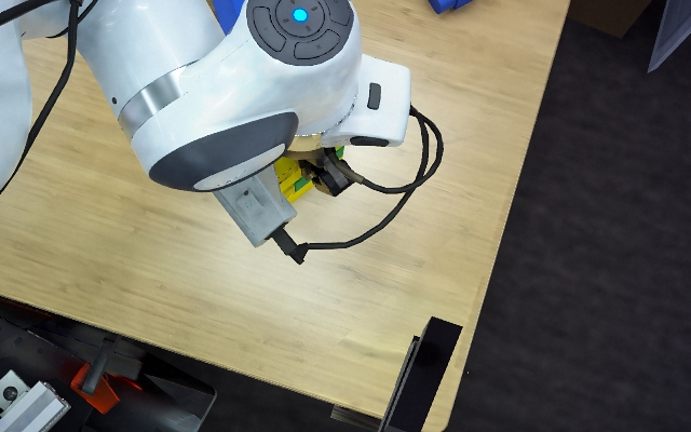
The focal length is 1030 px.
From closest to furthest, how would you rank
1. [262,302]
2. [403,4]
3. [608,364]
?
[262,302] → [403,4] → [608,364]

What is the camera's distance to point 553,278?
1890mm

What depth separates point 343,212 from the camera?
3.610 feet

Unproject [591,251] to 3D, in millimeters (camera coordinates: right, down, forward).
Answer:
(452, 65, 1904)

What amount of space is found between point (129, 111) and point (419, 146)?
47.8 centimetres

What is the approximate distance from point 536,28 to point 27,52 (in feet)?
1.837

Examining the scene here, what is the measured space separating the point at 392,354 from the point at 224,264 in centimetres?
20.0

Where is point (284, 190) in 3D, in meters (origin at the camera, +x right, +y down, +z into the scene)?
(-0.062, -0.026, 1.042)

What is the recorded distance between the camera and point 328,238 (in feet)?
3.589

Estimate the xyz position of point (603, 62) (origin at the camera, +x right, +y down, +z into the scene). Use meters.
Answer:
(0.494, -0.295, 1.983)

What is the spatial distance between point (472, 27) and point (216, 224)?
0.358m

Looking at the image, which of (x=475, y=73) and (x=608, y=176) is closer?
(x=475, y=73)

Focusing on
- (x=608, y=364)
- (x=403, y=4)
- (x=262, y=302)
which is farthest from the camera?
(x=608, y=364)

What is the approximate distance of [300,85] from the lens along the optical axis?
67.6 centimetres

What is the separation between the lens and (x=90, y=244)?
1.082 meters

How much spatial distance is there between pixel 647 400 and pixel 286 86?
1.375 meters

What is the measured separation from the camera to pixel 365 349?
3.513 feet

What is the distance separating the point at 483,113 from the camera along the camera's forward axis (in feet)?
3.707

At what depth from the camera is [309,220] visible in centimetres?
109.7

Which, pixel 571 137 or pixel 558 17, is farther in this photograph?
pixel 571 137

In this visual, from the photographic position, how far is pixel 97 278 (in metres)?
1.075

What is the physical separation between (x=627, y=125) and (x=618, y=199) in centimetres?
14.5
